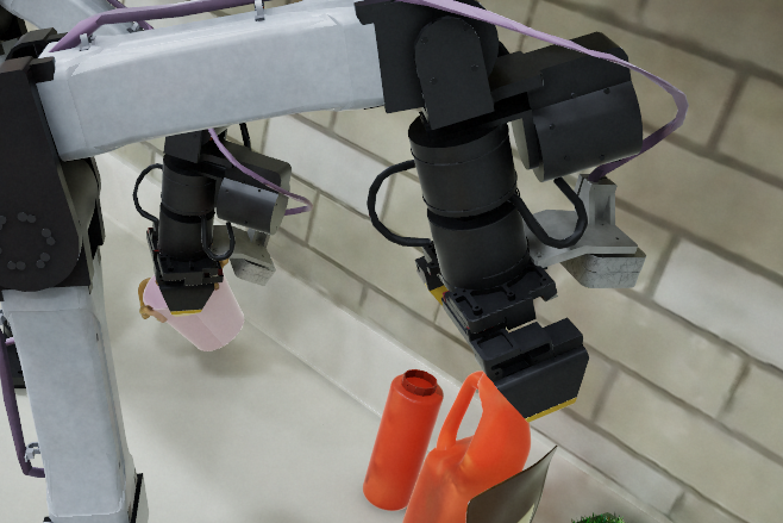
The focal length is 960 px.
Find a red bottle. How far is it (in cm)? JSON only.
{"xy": [405, 439], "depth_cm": 94.8}
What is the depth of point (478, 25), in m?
0.499
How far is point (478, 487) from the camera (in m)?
0.841
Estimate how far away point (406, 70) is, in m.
0.509
